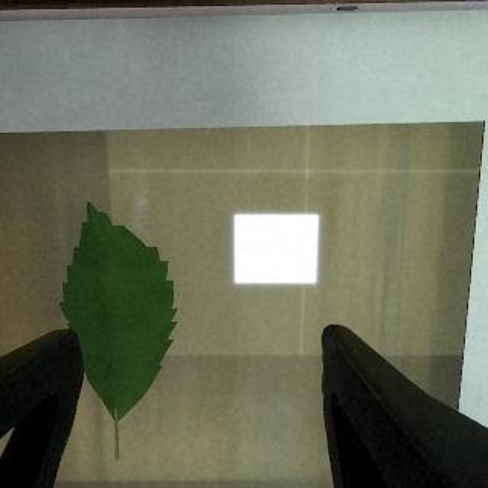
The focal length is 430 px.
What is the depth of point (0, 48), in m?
0.127
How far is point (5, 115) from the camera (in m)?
0.131
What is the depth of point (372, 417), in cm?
6.2
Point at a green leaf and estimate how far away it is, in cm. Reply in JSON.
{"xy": [131, 296], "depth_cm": 13.6}
